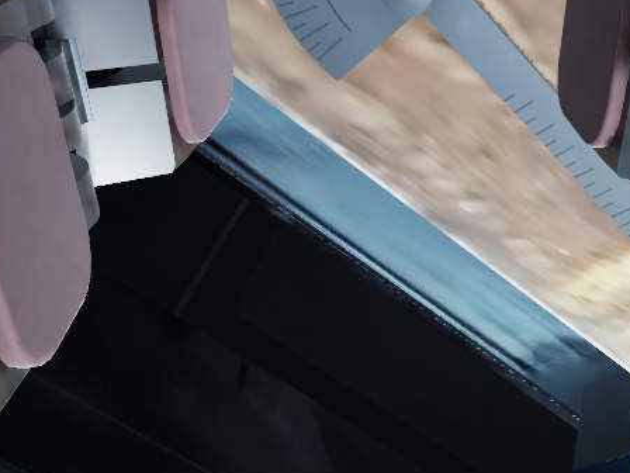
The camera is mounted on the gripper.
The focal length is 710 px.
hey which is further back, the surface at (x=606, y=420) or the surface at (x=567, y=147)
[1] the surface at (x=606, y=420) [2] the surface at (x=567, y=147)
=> [1] the surface at (x=606, y=420)
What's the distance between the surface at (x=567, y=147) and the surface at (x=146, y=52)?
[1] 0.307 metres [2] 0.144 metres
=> [2] 0.144 metres
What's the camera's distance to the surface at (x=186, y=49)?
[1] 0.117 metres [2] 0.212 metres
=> [1] 0.117 metres
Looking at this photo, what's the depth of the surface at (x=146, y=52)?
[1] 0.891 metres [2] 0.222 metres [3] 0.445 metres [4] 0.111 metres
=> [4] 0.111 metres
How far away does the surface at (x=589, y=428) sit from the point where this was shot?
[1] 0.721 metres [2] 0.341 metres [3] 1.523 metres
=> [2] 0.341 metres
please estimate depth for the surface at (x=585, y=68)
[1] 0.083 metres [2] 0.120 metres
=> [2] 0.120 metres
